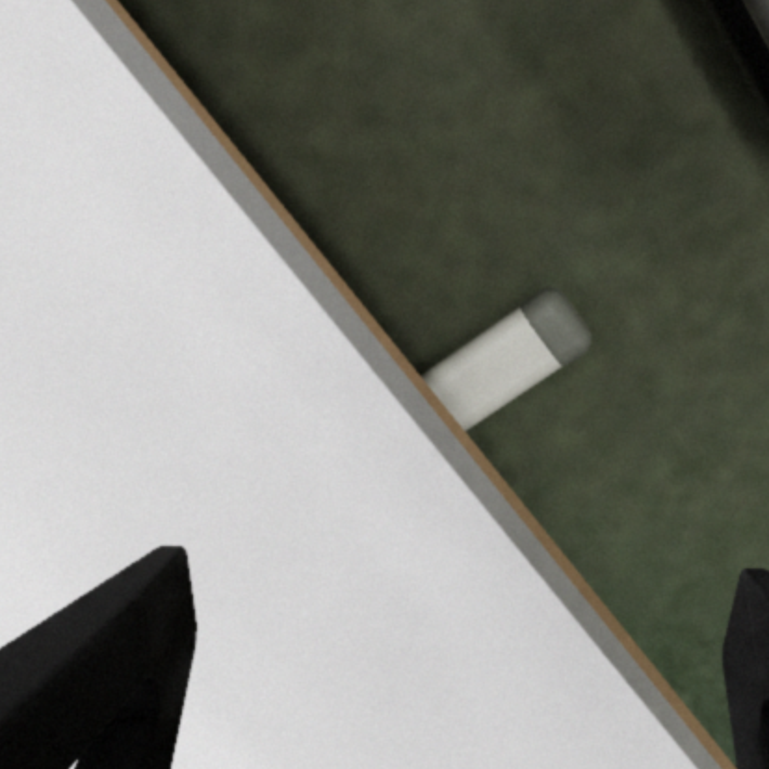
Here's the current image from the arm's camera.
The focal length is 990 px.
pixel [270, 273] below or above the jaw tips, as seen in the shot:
above
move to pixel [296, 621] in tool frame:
left 4 centimetres, down 9 centimetres and forward 9 centimetres
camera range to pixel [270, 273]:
21 centimetres
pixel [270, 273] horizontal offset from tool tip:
left 4 centimetres
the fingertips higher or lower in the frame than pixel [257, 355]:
lower
